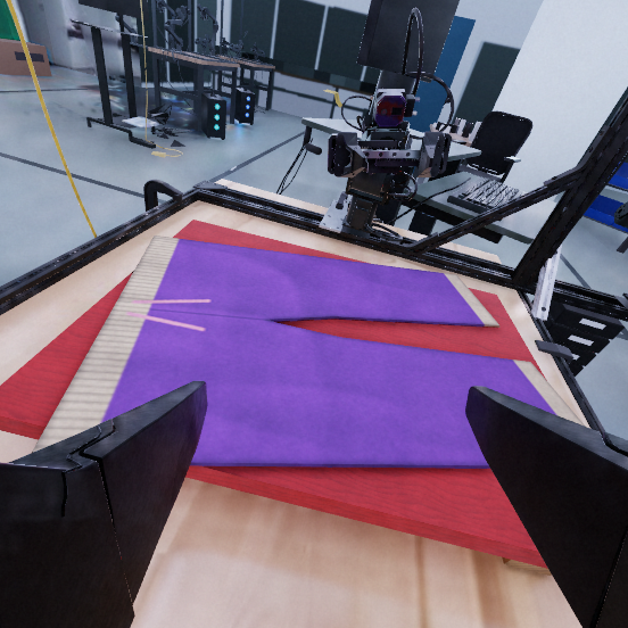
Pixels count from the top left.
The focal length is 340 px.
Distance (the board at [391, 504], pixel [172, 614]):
16.0 cm
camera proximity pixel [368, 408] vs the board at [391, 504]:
the board at [391, 504]
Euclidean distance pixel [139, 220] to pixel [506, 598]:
68.9 cm
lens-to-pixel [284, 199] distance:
88.1 cm
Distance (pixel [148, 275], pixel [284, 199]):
58.7 cm
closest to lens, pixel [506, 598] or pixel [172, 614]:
pixel [172, 614]
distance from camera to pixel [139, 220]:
59.5 cm
